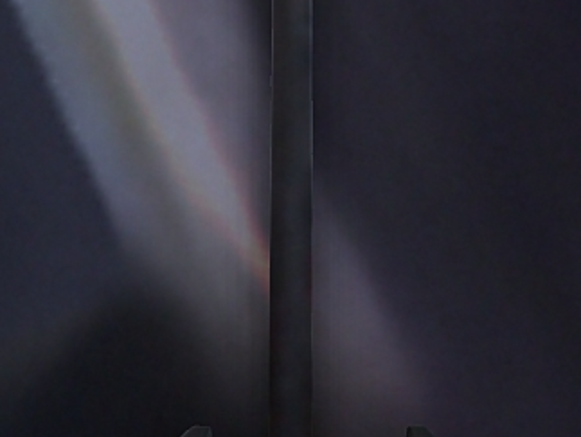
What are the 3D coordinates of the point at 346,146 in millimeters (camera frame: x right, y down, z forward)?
(12, -16, 137)

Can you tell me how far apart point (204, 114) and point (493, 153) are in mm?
63

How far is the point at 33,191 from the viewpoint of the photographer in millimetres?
126

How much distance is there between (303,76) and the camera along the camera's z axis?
0.390ft

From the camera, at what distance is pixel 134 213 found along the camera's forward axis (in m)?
0.129

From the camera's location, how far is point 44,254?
12.6 cm

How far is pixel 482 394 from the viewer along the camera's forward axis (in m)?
0.137

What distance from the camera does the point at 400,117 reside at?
0.455 feet

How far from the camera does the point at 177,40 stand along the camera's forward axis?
0.436ft

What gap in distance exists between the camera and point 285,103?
0.118 m

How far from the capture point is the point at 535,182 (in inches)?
5.59

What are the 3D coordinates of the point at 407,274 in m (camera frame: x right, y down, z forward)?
(0.024, 0.011, 0.136)

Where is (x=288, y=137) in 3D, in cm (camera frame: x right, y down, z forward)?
(0.0, -1.5, 11.7)
